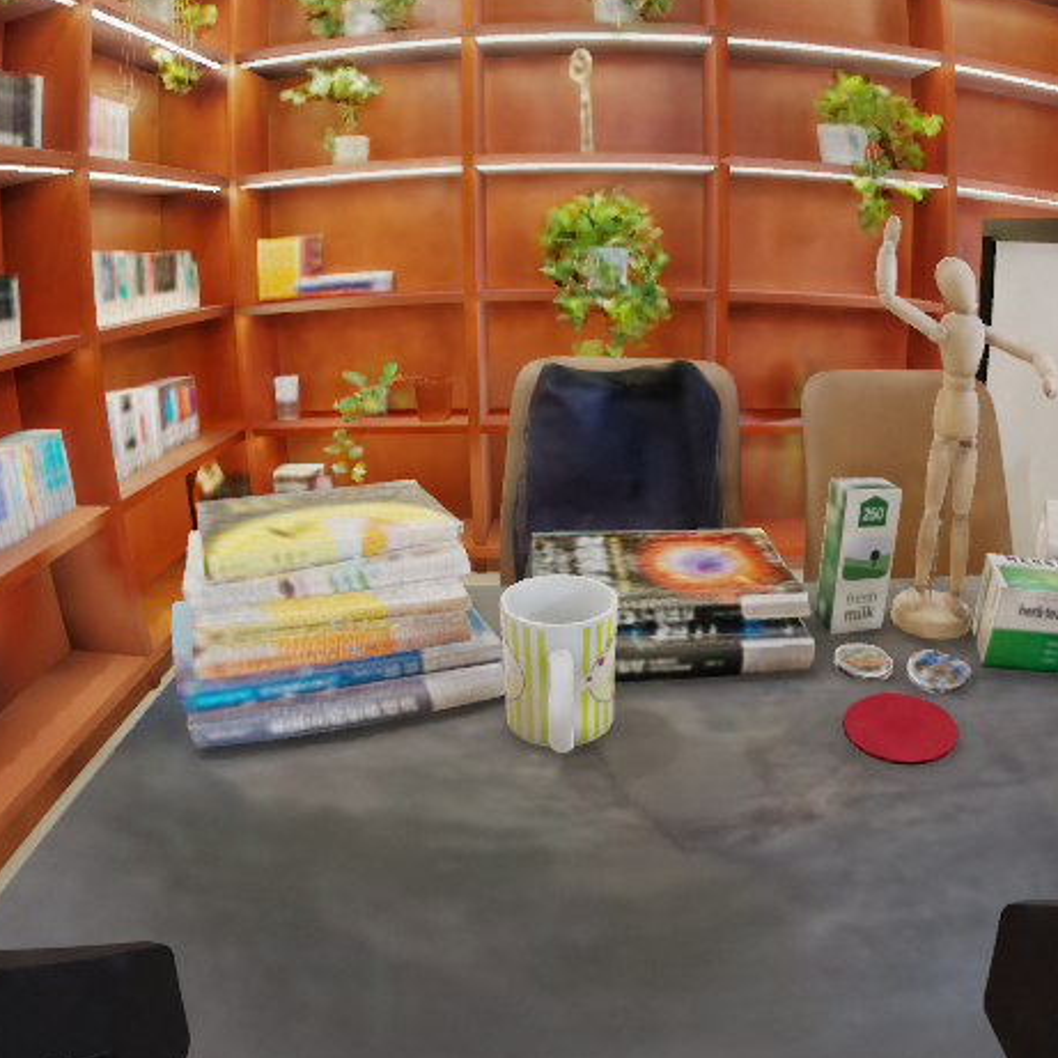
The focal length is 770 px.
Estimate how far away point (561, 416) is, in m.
1.22
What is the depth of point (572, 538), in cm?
72.4
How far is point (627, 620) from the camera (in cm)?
60.0
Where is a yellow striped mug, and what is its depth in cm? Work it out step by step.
Pixel: (547, 650)
Endpoints: (505, 663), (615, 663)
Size in pixels = 615 - 505 = 110 px
True size: about 7.2 cm
Distance = focal length * true size / size in pixels = 770 * 7.2 / 110 = 50.4 cm
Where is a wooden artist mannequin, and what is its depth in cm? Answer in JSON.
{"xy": [969, 343], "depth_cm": 55.5}
